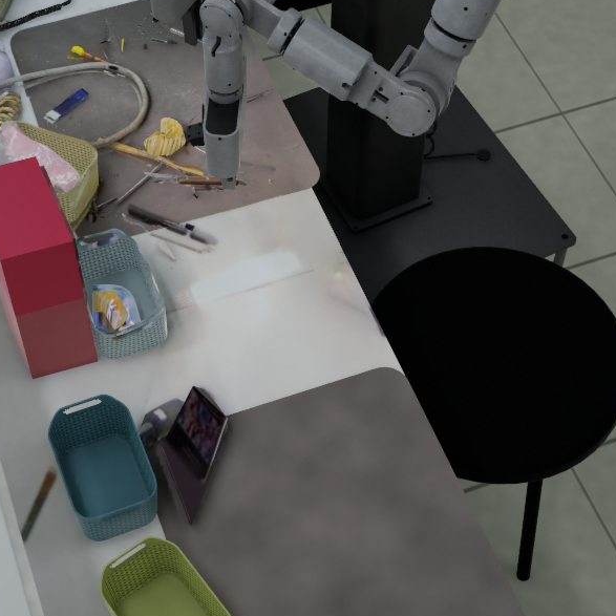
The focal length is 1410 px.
How far is the dark teal basket at column 110, row 489 from me, looking through this camera? In feet, please.

6.0

Calculate the distance from point column 251, row 431 to the red drawers at column 11, row 220. In feet, please.

1.4

Please identify which of the red drawers at column 11, row 220 and the stool at column 496, row 333 is nearest the camera.

red drawers

Tell me how far it is between the dark teal basket at column 110, row 489 and the stool at column 496, row 333. In feet, please.

2.5

Estimate depth: point column 57, row 347. In feet, please.

6.2

Which is the more distant of point column 468, row 370 and point column 364, row 434?

point column 468, row 370

Say the depth of point column 251, row 431. In feet, please.

6.1

Work out which of point column 450, row 364 and point column 428, row 585 is closer to the camera.

point column 428, row 585

